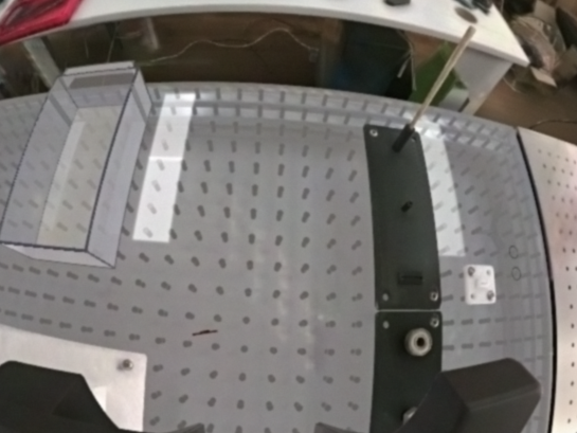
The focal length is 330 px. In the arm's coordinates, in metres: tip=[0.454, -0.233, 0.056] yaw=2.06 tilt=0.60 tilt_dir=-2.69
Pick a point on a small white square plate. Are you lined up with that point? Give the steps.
Small white square plate: at (472, 273)
Where the gripper would land if lowered vertically: (255, 392)
Gap right in the picture ≈ 0.218 m
Gap up in the picture ≈ 0.097 m
Picture right, in the arm's axes = (cos(yaw), sin(yaw)) = (cos(2.06), sin(2.06)) = (-0.470, 0.883)
Picture up, in the arm's axes = (-sin(yaw), cos(yaw)) = (-0.883, -0.470)
Move = gap right · picture right + gap up · picture up = 0.218 · (-0.470, 0.883) + 0.097 · (-0.883, -0.470) = (-0.188, 0.147) m
New position = tip + move = (0.454, -0.233) + (-0.188, 0.147) = (0.266, -0.086) m
Distance to move = √((-0.188)² + 0.147²) = 0.239 m
Lined up (within 0.02 m)? 0.239 ≥ 0.02, so no
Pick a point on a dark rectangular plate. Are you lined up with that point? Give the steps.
Dark rectangular plate: at (404, 263)
Where the gripper would land if lowered vertically: (255, 392)
Gap right in the picture ≈ 0.141 m
Gap up in the picture ≈ 0.111 m
Picture right, in the arm's axes = (cos(yaw), sin(yaw)) = (cos(2.06), sin(2.06)) = (-0.470, 0.883)
Picture up, in the arm's axes = (-sin(yaw), cos(yaw)) = (-0.883, -0.470)
Move = gap right · picture right + gap up · picture up = 0.141 · (-0.470, 0.883) + 0.111 · (-0.883, -0.470) = (-0.164, 0.072) m
New position = tip + move = (0.454, -0.233) + (-0.164, 0.072) = (0.290, -0.161) m
Distance to move = √((-0.164)² + 0.072²) = 0.179 m
Lined up (within 0.02 m)? 0.179 ≥ 0.02, so no
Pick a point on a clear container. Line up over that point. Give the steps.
Clear container: at (93, 181)
Where the gripper would land if lowered vertically: (255, 392)
Gap right in the picture ≈ -0.169 m
Gap up in the picture ≈ 0.197 m
Picture right, in the arm's axes = (cos(yaw), sin(yaw)) = (cos(2.06), sin(2.06)) = (-0.470, 0.883)
Picture up, in the arm's axes = (-sin(yaw), cos(yaw)) = (-0.883, -0.470)
Move = gap right · picture right + gap up · picture up = -0.169 · (-0.470, 0.883) + 0.197 · (-0.883, -0.470) = (-0.095, -0.242) m
New position = tip + move = (0.454, -0.233) + (-0.095, -0.242) = (0.359, -0.475) m
Distance to move = √((-0.095)² + (-0.242)²) = 0.260 m
Lined up to begin with (within 0.02 m)? 0.260 ≥ 0.02, so no
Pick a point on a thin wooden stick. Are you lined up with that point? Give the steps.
Thin wooden stick: at (425, 104)
Where the gripper would land if lowered vertically: (255, 392)
Gap right in the picture ≈ 0.148 m
Gap up in the picture ≈ 0.233 m
Picture right, in the arm's axes = (cos(yaw), sin(yaw)) = (cos(2.06), sin(2.06)) = (-0.470, 0.883)
Picture up, in the arm's axes = (-sin(yaw), cos(yaw)) = (-0.883, -0.470)
Move = gap right · picture right + gap up · picture up = 0.148 · (-0.470, 0.883) + 0.233 · (-0.883, -0.470) = (-0.275, 0.021) m
New position = tip + move = (0.454, -0.233) + (-0.275, 0.021) = (0.179, -0.212) m
Distance to move = √((-0.275)² + 0.021²) = 0.276 m
Lined up (within 0.02 m)? 0.276 ≥ 0.02, so no
